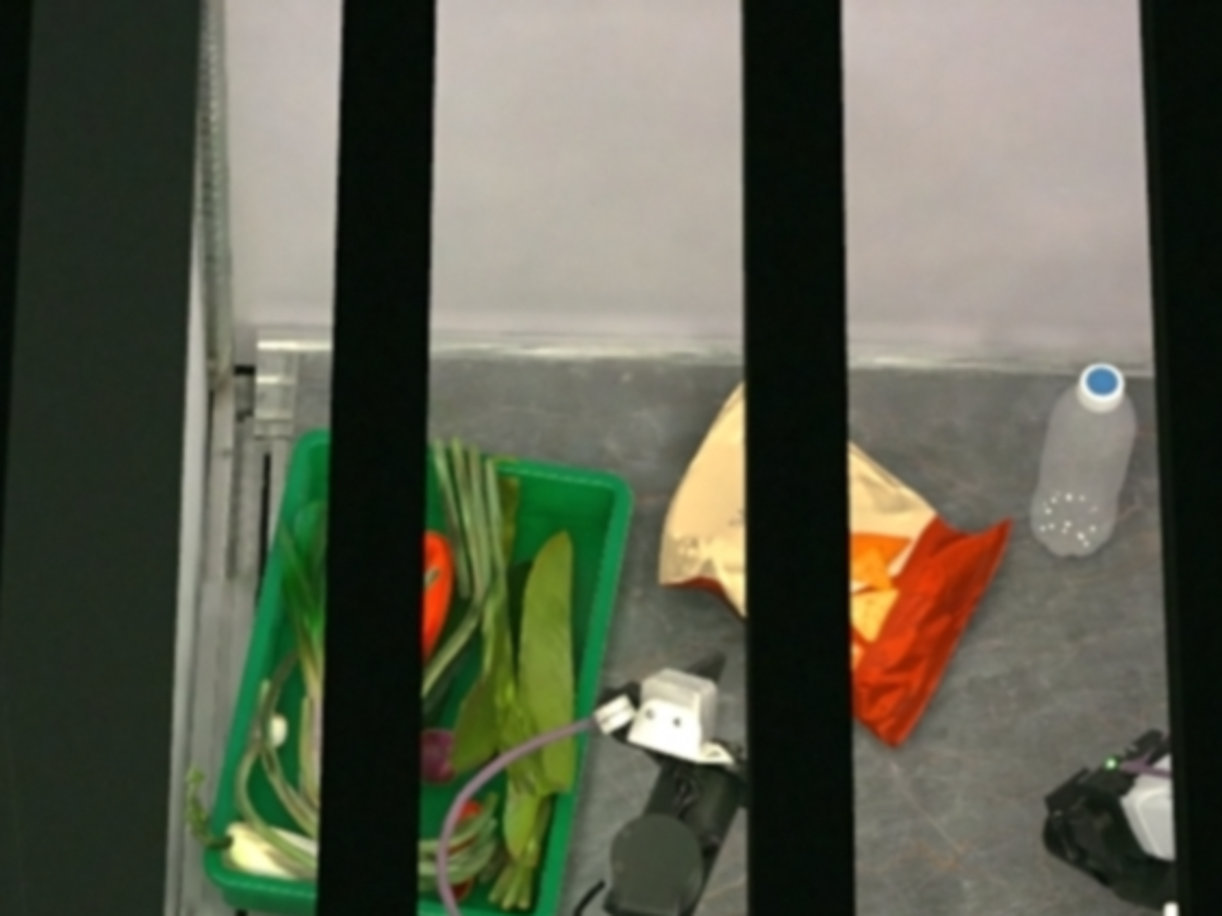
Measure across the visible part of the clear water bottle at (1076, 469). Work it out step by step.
Actual size: about 6.0 cm
Edge pixels: (1040, 462), (1124, 480)
Size in pixels = sqrt((1124 - 1040)^2 + (480 - 462)^2) = 86 px
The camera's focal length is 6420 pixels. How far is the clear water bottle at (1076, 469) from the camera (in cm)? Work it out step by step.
Distance = focal length * actual size / size in pixels = 6420 * 6.0 / 86 = 447.9 cm
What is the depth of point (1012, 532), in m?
4.643
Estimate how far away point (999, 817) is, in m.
4.534
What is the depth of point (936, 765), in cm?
455.4
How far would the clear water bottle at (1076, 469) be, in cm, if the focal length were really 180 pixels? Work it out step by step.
Distance = focal length * actual size / size in pixels = 180 * 6.0 / 86 = 12.6 cm
